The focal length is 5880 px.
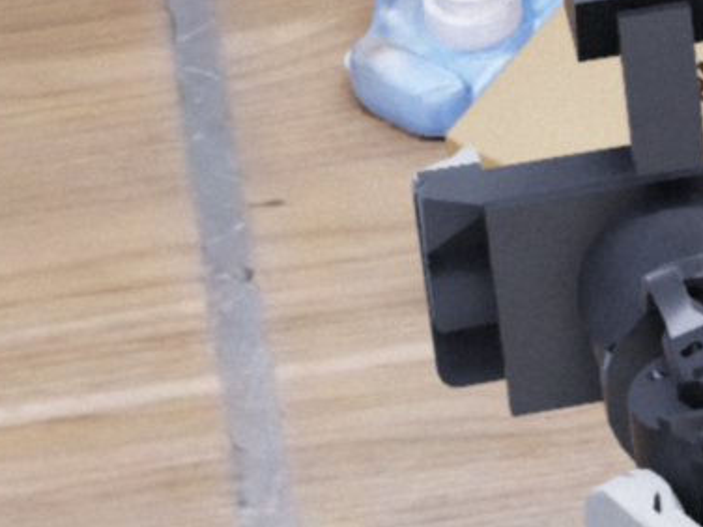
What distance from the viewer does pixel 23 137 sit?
2.132 metres

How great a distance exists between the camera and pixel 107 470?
2016 millimetres

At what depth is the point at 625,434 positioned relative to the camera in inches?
62.64

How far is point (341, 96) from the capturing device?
2131 millimetres

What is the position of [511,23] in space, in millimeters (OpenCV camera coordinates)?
(57, -86, 2105)

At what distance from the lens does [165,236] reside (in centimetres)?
209.1

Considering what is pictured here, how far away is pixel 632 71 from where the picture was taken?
1602mm

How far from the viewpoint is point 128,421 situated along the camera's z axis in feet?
6.663

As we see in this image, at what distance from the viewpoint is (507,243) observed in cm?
163.5

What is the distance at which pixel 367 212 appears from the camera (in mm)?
2090
